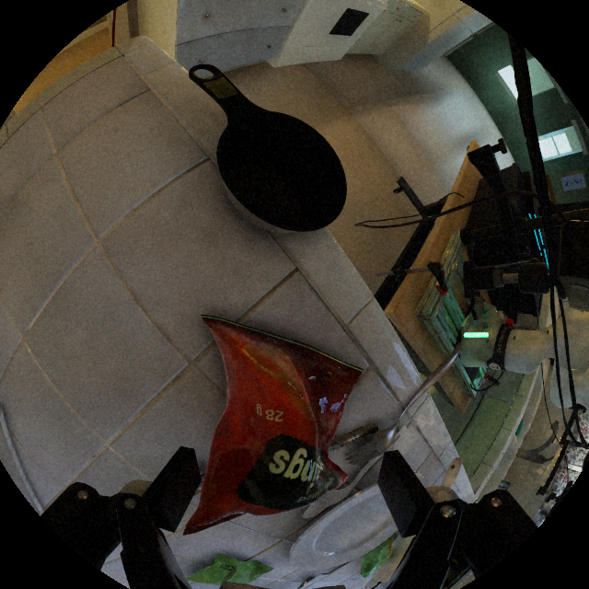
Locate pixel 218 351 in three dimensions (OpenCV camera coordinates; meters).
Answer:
(-0.053, 0.039, 0.152)

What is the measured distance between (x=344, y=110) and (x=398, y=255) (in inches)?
44.57

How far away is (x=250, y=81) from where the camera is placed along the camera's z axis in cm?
105.2

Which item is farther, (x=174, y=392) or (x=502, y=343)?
(x=502, y=343)

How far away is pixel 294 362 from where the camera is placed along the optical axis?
0.480ft

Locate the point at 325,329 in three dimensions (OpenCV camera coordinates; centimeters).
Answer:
(2.4, 2.7, 18.2)

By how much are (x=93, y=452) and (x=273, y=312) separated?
201 millimetres

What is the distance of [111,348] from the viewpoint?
0.12 metres

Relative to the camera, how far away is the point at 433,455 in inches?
9.91

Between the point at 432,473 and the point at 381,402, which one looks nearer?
the point at 381,402

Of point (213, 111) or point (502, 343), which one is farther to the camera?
point (502, 343)

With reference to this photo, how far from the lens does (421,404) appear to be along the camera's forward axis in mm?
231

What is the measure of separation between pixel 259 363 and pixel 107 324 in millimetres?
113

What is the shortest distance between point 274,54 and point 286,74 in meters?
0.20

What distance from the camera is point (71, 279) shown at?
0.367ft

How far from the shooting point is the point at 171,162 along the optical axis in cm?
13.8

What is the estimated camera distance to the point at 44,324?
0.10 metres
